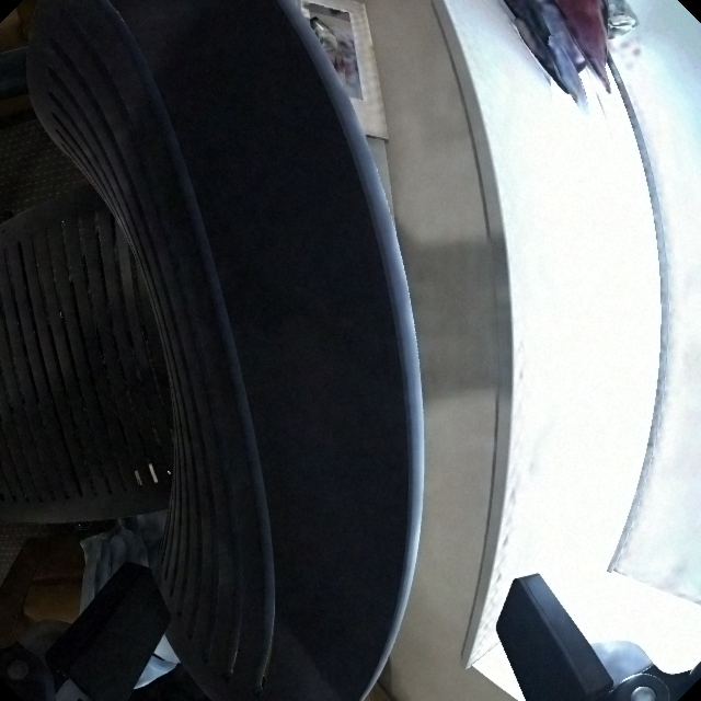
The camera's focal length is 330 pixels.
- Image vertical correction to aim the fingers at the black chair @ (240, 195): Up
- Image vertical correction to aim the fingers at point (232, 310): Up
- Image vertical correction to aim the fingers at point (152, 287): Up
